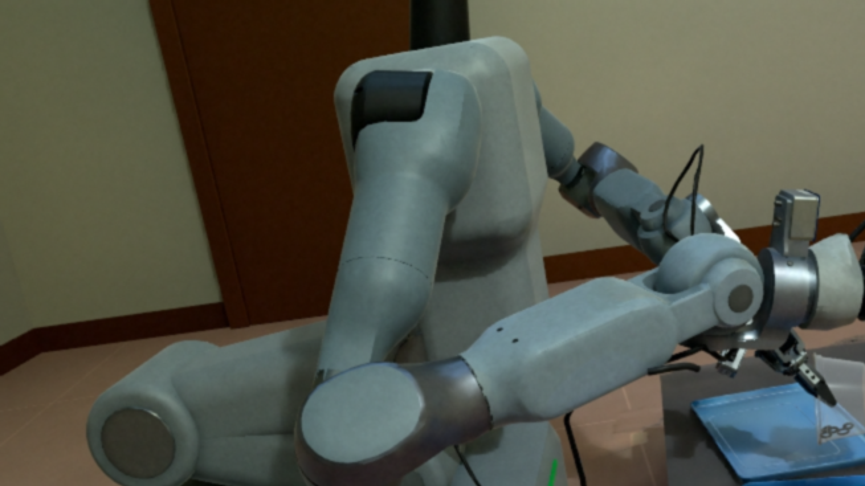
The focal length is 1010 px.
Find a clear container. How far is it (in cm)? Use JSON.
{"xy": [856, 384], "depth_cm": 128.3}
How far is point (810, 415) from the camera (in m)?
1.518
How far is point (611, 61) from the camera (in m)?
3.065
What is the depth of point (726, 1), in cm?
298.2
